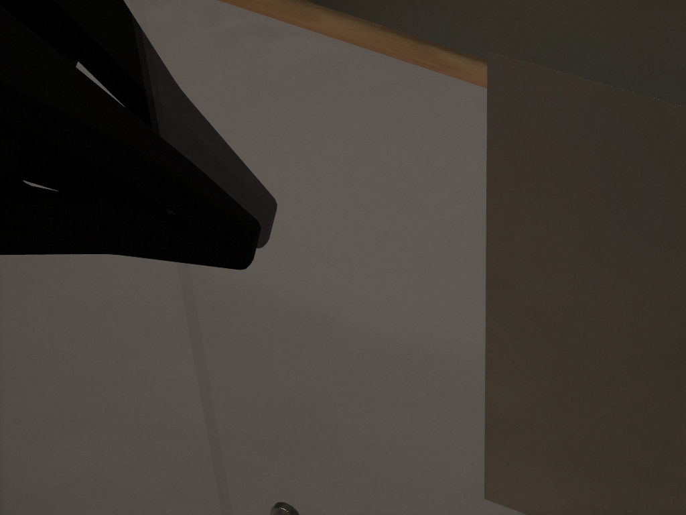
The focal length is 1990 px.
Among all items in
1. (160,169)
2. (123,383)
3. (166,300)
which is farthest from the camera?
(166,300)

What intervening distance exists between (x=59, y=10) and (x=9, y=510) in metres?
0.19

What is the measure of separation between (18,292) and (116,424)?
0.09 m

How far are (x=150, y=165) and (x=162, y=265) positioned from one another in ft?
0.89

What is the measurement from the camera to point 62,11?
0.42m

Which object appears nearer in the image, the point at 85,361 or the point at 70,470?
the point at 70,470

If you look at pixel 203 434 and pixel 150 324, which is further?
pixel 150 324

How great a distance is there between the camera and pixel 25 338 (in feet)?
2.12

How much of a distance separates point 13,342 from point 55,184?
18.8 cm

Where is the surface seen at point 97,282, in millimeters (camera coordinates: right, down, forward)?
(-84, 9, 680)

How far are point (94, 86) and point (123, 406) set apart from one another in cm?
21.2

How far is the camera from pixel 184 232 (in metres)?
0.43

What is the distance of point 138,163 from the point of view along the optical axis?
0.42 m

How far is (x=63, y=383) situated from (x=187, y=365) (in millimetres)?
40

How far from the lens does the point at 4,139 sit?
435 mm

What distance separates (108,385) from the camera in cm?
62.4

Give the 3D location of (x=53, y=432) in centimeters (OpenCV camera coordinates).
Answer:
(-8.8, 5.3, 60.2)

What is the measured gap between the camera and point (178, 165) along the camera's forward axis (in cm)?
42.3

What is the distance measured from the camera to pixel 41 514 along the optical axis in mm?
567

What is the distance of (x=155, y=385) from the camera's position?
0.62 m

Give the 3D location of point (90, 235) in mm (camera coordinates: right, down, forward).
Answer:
(-56, -5, 442)

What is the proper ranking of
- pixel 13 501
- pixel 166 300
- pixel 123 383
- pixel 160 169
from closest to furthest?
pixel 160 169 → pixel 13 501 → pixel 123 383 → pixel 166 300

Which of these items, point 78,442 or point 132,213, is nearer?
point 132,213
